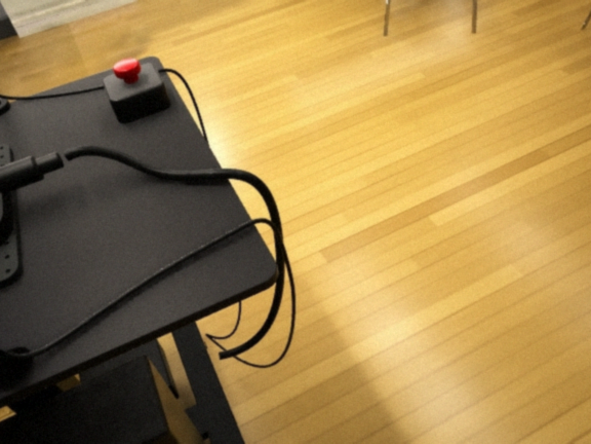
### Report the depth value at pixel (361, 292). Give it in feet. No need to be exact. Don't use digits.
five feet

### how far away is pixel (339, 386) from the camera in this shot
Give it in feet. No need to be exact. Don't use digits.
four feet

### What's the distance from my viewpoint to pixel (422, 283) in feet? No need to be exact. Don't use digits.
five feet

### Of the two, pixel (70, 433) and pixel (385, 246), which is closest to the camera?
pixel (70, 433)

